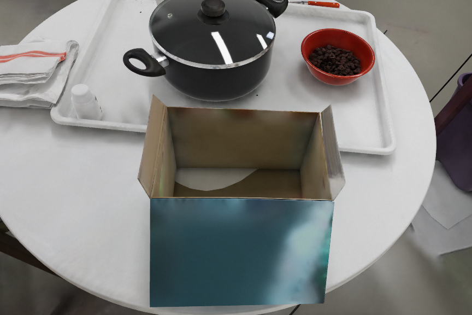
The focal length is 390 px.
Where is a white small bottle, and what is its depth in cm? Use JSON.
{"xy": [82, 103], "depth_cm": 69.3}
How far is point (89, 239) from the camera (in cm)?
61.2
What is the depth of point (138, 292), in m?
0.57
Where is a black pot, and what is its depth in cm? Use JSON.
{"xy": [224, 86], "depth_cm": 74.5}
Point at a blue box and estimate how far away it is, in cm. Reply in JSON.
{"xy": [270, 256], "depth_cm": 51.1}
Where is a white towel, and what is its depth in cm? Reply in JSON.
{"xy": [45, 77], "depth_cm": 71.5}
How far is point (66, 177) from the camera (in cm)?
66.9
